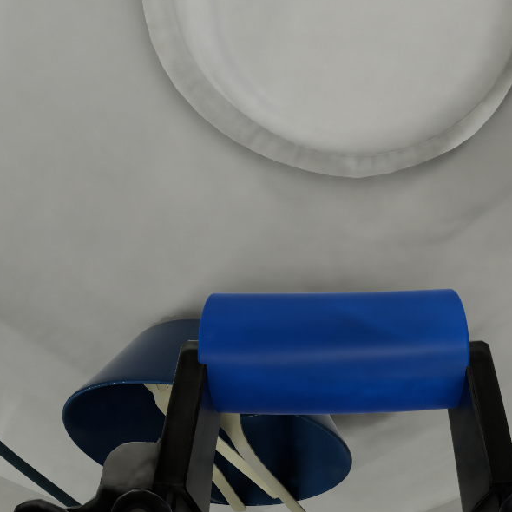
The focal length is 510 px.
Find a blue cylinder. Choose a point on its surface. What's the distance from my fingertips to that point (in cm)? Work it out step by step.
Where the fingertips would meet: pixel (333, 351), depth ≈ 12.1 cm
Blue cylinder: pixel (296, 356), depth ≈ 10.4 cm
Ahead = object depth − fingertip depth = 10.4 − 12.1 = -1.7 cm
Right of the fingertips ≈ -0.8 cm
Down from the fingertips ≈ -0.4 cm
Total distance = √(ahead² + right² + down²) = √((-1.7)² + (-0.8)² + (-0.4)²) = 1.9 cm
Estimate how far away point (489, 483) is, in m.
0.082
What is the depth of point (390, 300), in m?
0.113
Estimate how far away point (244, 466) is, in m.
0.306
